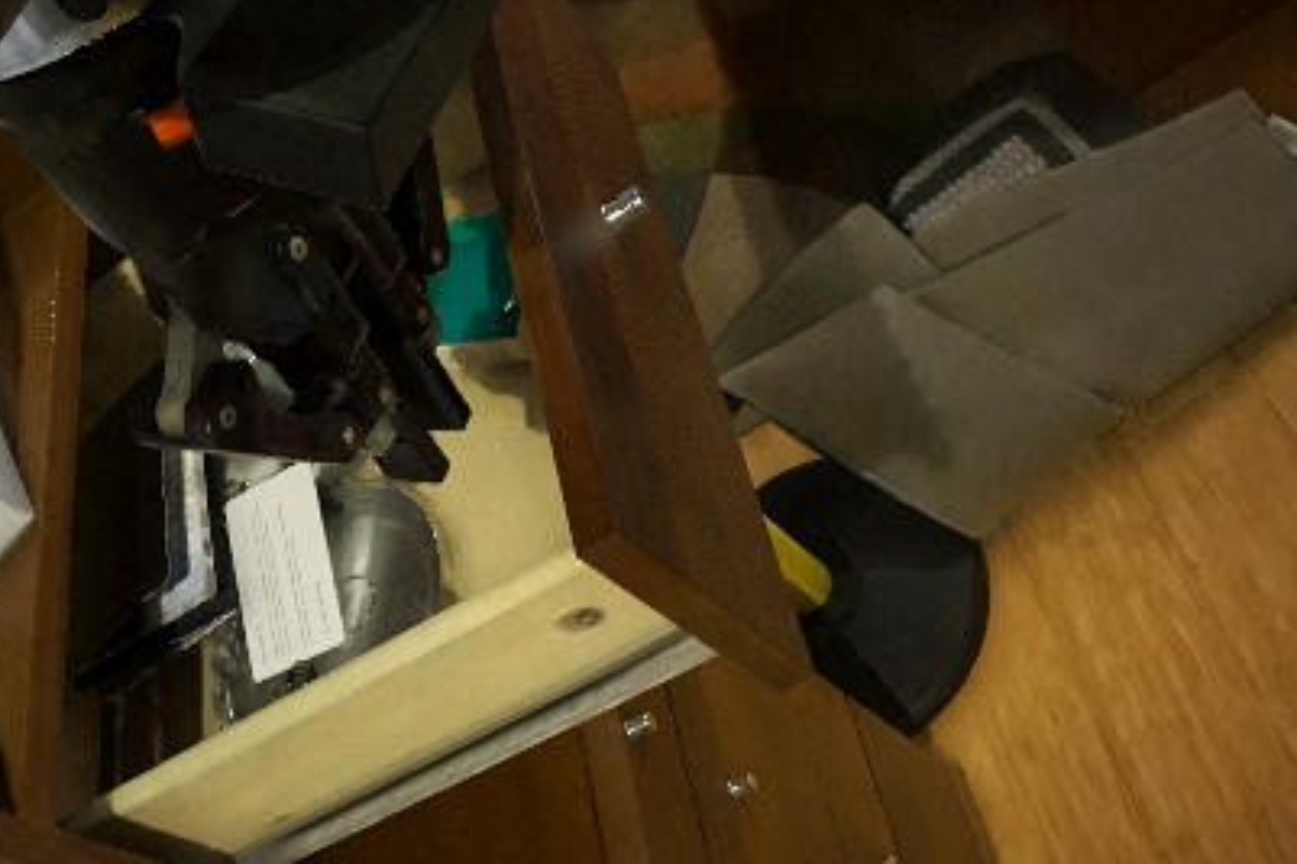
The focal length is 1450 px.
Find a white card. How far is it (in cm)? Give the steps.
Location: (299, 600)
Opposite edges: (265, 482), (300, 659)
Apparent size = √((300 − 265)² + (659 − 482)²) = 180 px
Actual size ≈ 8.3 cm
Depth = focal length × actual size / apparent size = 1450 × 8.3 / 180 = 66.9 cm
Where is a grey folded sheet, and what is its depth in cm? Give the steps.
Location: (1085, 247)
Opposite edges: (802, 443), (1264, 113)
Apparent size = √((1264 − 802)² + (443 − 113)²) = 568 px
Actual size ≈ 58.8 cm
Depth = focal length × actual size / apparent size = 1450 × 58.8 / 568 = 150.1 cm
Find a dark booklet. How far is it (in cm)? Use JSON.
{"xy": [140, 655], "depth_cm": 64.6}
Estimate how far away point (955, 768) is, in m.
1.43
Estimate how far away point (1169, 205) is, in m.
1.49
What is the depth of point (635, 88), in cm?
220.8
